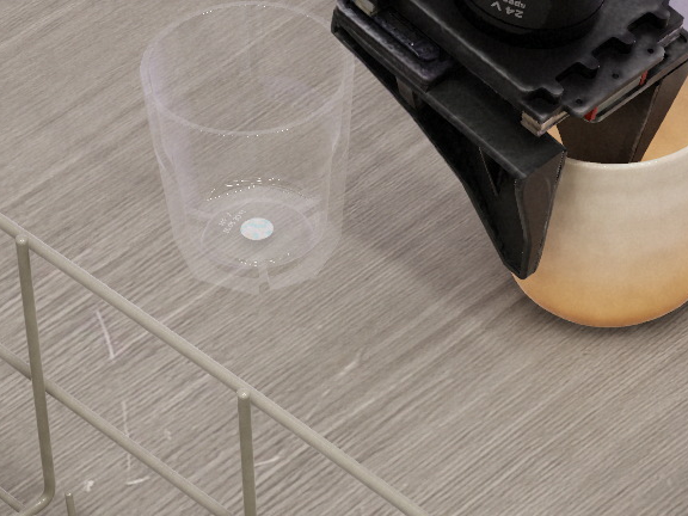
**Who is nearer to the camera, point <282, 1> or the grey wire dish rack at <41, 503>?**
The grey wire dish rack at <41, 503> is nearer the lens.

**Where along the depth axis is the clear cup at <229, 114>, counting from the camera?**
Maybe 1.46 meters.

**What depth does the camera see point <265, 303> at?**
Its depth is about 1.44 meters.

